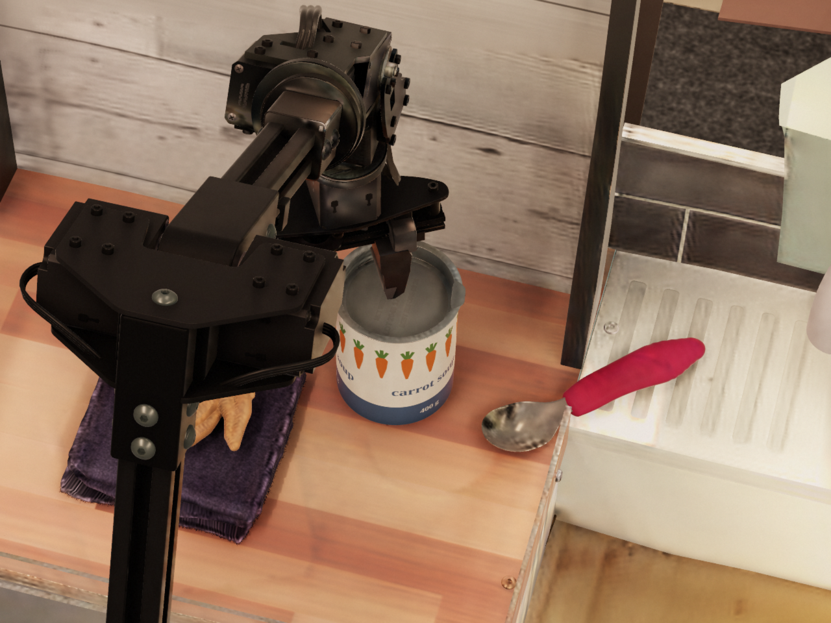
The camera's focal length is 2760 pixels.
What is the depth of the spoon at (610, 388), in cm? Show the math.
Actual span ≈ 12.8 cm
Edge pixels: (487, 440), (705, 348)
Span in pixels = √((705 - 487)² + (440 - 348)²) = 237 px
Distance from the camera = focal length · actual span / span in pixels = 2760 · 12.8 / 237 = 149.1 cm
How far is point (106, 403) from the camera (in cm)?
141.5
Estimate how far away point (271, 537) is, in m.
1.388
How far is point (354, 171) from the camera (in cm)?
126.9
